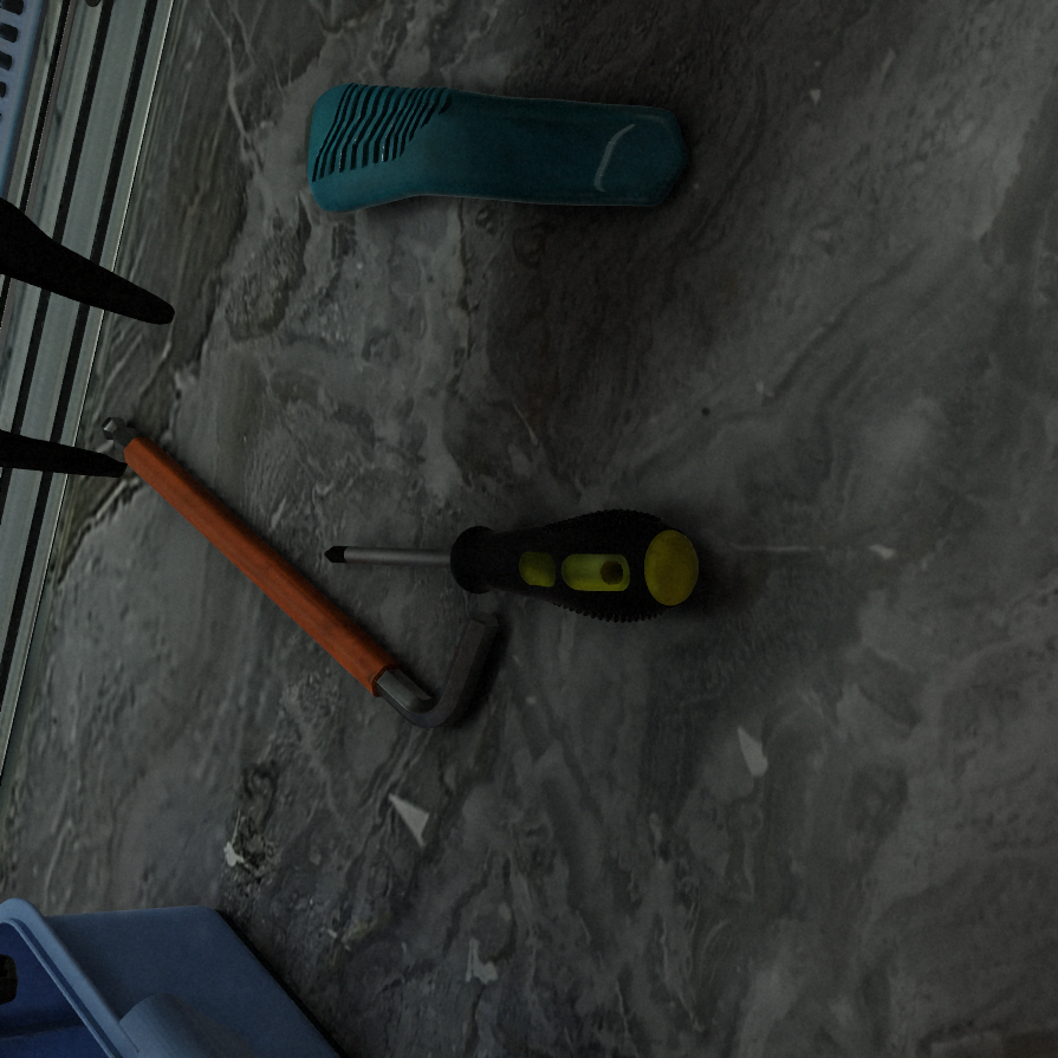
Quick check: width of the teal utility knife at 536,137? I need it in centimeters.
2.9
